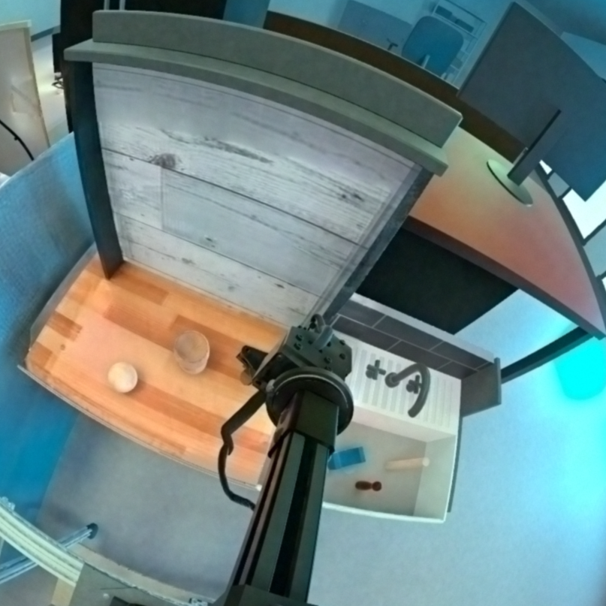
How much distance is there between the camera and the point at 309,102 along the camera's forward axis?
0.179m

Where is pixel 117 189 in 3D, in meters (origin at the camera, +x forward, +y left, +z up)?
(0.331, 0.239, 0.145)

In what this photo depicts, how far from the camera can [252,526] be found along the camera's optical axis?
90 millimetres

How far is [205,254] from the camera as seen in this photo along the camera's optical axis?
0.399m

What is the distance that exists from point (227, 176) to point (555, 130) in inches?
36.49

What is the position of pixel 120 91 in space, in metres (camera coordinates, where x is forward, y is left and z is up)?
(0.216, 0.178, 0.206)

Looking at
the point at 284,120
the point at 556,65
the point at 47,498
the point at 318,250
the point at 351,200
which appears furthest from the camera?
the point at 47,498

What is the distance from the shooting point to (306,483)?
0.110m

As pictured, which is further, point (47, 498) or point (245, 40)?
point (47, 498)

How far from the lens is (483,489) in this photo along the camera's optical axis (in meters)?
1.007

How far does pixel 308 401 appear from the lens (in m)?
0.151

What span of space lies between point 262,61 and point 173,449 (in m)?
0.442

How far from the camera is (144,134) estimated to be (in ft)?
0.844

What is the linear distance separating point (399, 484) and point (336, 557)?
53.1cm

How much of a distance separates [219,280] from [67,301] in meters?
0.262

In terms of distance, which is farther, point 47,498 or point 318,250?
point 47,498

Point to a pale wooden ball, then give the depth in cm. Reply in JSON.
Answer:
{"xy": [123, 374], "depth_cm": 34.8}

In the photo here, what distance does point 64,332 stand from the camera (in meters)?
0.376
